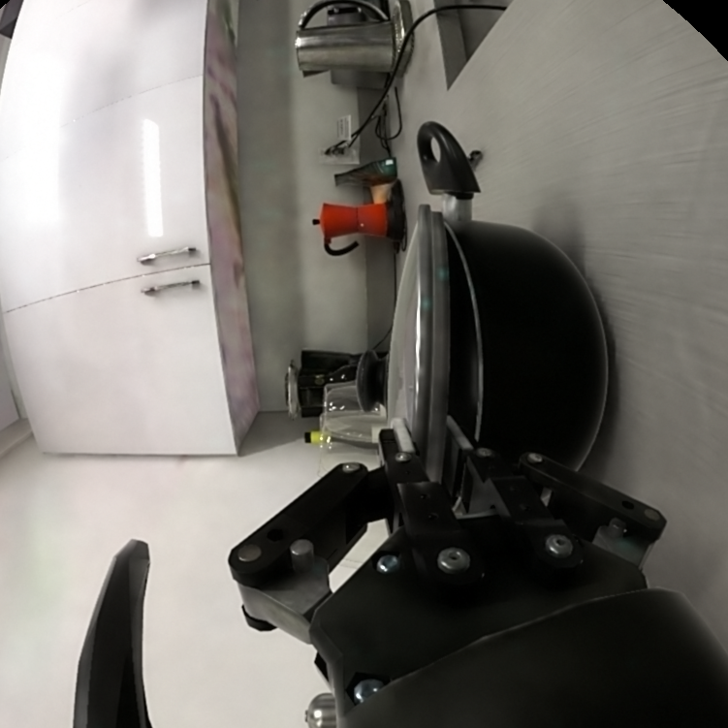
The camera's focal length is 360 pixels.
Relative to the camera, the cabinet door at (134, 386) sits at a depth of 87 cm.
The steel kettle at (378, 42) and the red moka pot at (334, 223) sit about 50 cm from each other.
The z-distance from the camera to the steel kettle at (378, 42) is 61 cm.
